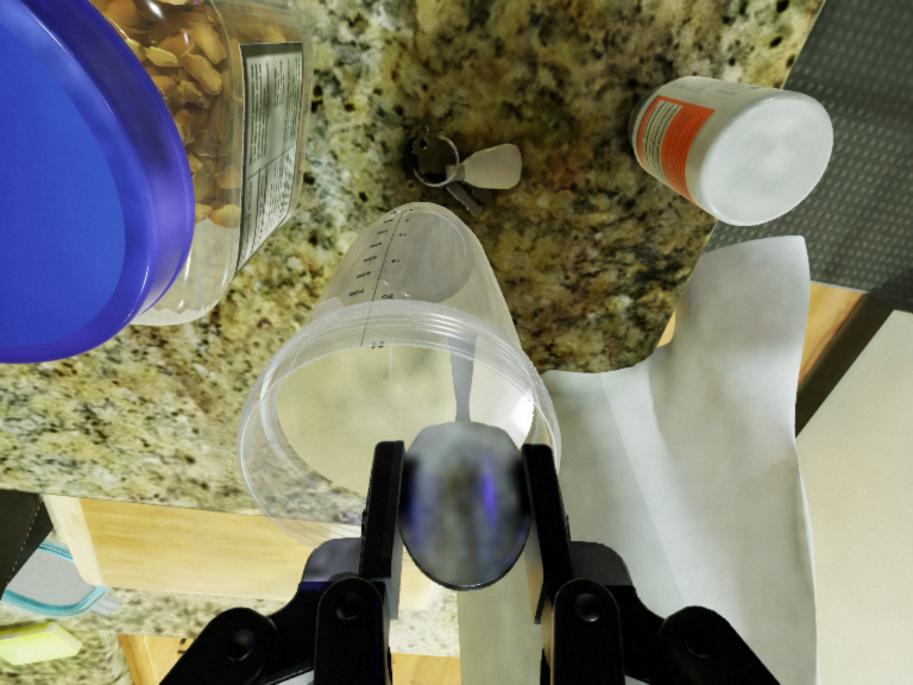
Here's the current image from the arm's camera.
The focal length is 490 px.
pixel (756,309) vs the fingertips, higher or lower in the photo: Higher.
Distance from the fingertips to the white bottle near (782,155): 17.2 cm.
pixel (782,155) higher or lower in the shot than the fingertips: Higher.
